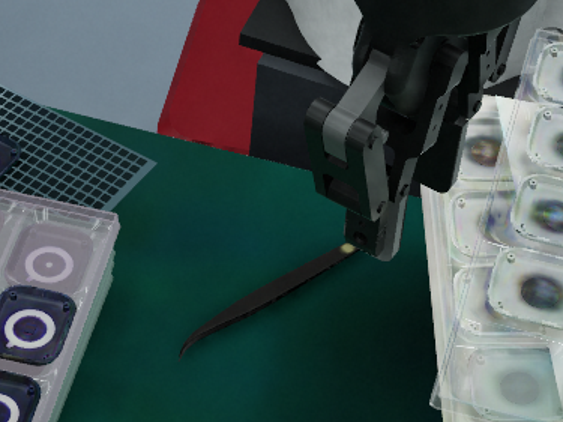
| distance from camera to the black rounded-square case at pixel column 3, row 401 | 92.8 cm. |
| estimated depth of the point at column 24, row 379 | 93.3 cm. |
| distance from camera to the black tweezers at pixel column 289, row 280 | 104.1 cm. |
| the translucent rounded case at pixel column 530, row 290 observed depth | 83.3 cm. |
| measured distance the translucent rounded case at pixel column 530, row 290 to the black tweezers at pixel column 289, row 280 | 23.0 cm. |
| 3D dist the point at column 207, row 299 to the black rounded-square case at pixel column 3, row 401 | 14.5 cm. |
